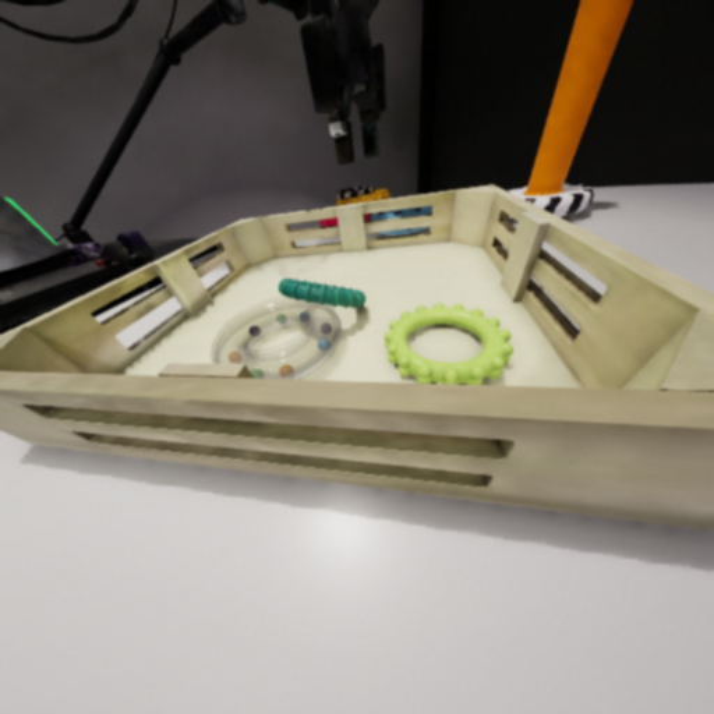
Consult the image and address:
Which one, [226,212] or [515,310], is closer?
[515,310]

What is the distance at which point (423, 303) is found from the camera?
0.579 feet

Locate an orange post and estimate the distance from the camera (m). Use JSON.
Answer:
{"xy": [601, 16], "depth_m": 0.197}

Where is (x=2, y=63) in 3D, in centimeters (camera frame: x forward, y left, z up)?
(78.3, 122.6, 101.4)

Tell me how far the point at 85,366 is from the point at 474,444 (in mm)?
225

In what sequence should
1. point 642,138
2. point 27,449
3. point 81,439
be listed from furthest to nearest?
point 642,138
point 27,449
point 81,439

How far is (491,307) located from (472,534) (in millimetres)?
138

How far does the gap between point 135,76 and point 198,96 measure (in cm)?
20.5

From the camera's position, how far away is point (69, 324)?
139mm

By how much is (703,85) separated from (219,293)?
112.8cm

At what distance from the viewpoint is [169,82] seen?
91.7cm

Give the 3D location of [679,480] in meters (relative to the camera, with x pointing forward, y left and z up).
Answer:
(0.052, -0.074, -0.028)

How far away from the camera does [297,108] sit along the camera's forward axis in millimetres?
1074

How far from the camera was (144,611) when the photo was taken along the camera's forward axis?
0.072 meters

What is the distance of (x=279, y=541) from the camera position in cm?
8.1

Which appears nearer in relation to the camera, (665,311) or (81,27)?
(665,311)

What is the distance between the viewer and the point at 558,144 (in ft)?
0.828

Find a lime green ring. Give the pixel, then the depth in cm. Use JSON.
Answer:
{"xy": [448, 371], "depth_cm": 10.6}

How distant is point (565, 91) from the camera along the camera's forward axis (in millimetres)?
231
